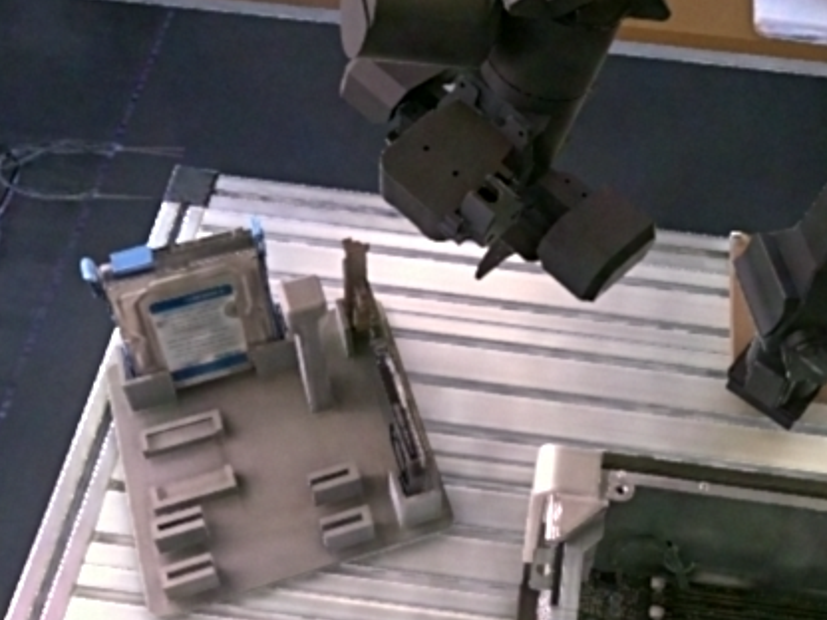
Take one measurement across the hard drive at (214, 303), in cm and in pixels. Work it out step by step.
True size: about 10.8 cm
Opposite edges: (117, 328), (270, 289)
Size in the image = sqrt((270 - 117)^2 + (328 - 289)^2) = 158 px
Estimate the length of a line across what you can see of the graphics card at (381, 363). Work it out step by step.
True size: about 18.8 cm
Opposite edges: (345, 238), (419, 494)
Size in the image = sqrt((419 - 345)^2 + (494 - 238)^2) = 266 px
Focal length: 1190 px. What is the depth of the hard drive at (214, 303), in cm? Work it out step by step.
Depth = focal length * true size / size in the image = 1190 * 10.8 / 158 = 81.3 cm
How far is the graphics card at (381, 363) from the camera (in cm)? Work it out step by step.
Depth = focal length * true size / size in the image = 1190 * 18.8 / 266 = 84.1 cm
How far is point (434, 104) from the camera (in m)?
0.651
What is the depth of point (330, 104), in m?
2.248
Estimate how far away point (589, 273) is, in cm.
60.0
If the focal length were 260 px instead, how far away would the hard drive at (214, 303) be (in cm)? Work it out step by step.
Depth = focal length * true size / size in the image = 260 * 10.8 / 158 = 17.8 cm
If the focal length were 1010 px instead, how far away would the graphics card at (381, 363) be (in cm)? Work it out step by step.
Depth = focal length * true size / size in the image = 1010 * 18.8 / 266 = 71.4 cm
